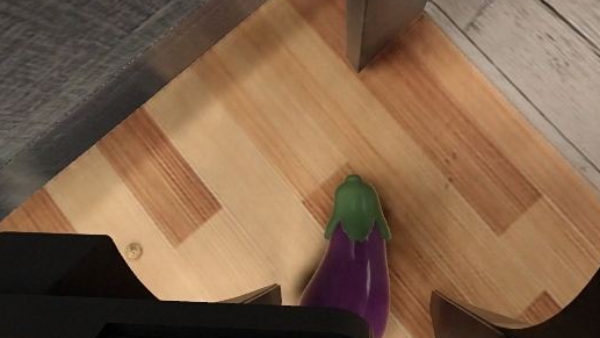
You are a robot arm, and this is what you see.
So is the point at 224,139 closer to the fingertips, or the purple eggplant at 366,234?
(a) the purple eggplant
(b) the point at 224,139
a
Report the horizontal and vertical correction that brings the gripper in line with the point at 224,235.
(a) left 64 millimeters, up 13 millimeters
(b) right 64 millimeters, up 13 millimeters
a
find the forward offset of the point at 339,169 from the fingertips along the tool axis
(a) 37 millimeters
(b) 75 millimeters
a
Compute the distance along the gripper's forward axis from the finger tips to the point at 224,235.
20 millimeters
